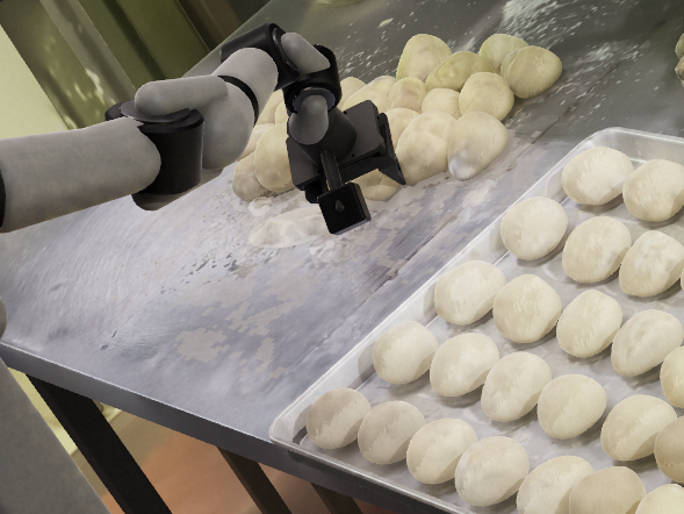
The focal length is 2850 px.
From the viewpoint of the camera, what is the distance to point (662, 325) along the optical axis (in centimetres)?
239.6

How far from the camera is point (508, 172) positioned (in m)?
2.894

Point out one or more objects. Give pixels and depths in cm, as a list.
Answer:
- tray dough ball (596, 177): 267.4 cm

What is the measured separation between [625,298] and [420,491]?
26.2 cm

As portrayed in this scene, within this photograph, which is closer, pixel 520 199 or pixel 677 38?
pixel 520 199

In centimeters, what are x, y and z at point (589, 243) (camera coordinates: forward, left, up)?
(257.2, -22.3, 1.2)

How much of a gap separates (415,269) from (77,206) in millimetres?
492

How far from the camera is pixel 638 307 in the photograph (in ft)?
8.218

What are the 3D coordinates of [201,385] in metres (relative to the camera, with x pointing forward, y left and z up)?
(2.863, 0.141, -0.129)

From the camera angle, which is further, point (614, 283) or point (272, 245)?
point (272, 245)

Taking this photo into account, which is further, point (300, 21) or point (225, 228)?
point (300, 21)

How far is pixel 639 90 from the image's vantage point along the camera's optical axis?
2.893 m

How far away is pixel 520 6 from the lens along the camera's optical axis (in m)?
3.192

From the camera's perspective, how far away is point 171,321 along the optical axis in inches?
118.43

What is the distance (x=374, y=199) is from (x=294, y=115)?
179 mm

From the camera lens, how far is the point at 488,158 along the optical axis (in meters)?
2.916

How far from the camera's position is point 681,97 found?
2.836 meters

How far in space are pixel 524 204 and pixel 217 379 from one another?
0.391 metres
